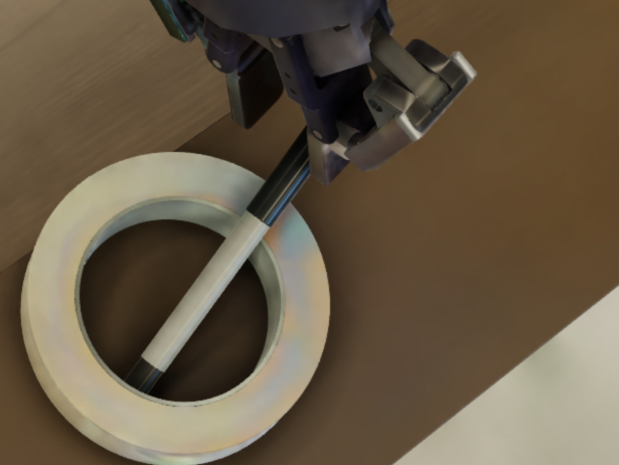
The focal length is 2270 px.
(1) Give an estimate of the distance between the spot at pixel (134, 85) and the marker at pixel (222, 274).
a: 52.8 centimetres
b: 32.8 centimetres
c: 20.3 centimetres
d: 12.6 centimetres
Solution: c
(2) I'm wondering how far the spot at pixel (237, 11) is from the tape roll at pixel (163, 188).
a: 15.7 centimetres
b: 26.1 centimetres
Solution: a
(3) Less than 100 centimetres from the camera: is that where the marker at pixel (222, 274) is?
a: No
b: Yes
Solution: b
